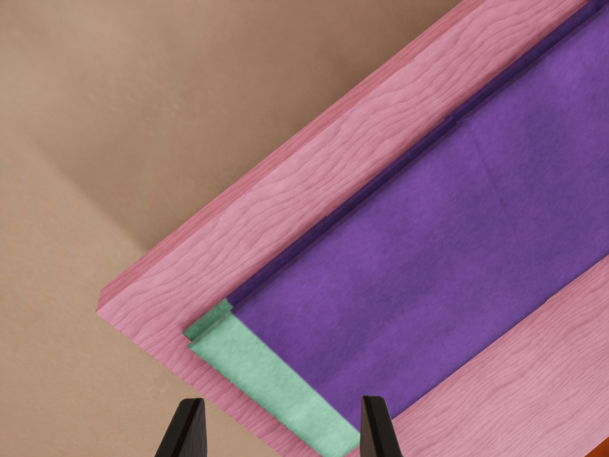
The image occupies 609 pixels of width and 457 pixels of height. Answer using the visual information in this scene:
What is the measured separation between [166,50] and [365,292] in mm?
159

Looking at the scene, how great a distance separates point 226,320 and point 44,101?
5.58 inches

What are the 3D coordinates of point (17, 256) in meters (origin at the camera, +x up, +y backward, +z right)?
(-0.015, -0.228, -0.157)

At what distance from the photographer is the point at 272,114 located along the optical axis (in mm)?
243

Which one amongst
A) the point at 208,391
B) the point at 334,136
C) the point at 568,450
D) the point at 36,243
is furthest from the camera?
the point at 568,450

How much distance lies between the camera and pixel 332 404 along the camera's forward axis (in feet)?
0.721

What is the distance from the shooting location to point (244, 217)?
0.579ft

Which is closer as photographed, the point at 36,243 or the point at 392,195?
the point at 392,195

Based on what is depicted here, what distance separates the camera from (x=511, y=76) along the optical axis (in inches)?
7.35

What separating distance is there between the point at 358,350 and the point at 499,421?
150mm

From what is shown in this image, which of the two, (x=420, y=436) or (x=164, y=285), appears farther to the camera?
(x=420, y=436)

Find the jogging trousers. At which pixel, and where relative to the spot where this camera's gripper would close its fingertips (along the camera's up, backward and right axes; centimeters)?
[544, 140], offset (9.9, -7.7, 12.1)

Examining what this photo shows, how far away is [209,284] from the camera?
0.183 meters

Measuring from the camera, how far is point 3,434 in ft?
0.861

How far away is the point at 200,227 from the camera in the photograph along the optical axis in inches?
6.81

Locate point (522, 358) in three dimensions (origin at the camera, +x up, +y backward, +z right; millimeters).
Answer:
(-84, -270, 141)

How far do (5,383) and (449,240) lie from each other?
27.0 cm

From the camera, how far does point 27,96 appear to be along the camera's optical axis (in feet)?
0.667
